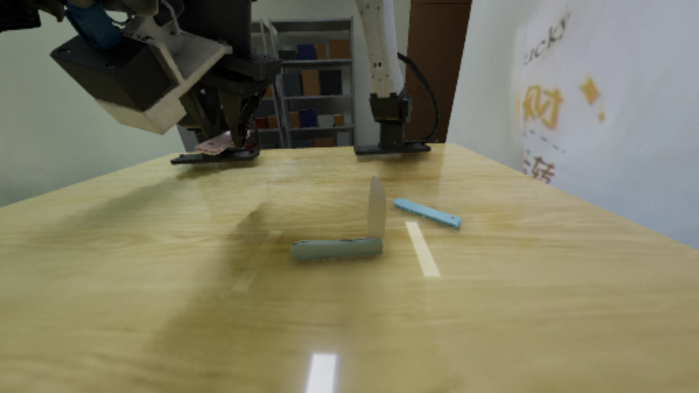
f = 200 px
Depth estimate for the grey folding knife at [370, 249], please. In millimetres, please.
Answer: 201 millimeters or so.
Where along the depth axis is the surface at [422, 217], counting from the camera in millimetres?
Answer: Around 270 millimeters.
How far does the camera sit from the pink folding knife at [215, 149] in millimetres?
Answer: Looks like 211 millimeters.
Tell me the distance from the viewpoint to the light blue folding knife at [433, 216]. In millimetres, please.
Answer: About 256 millimeters.
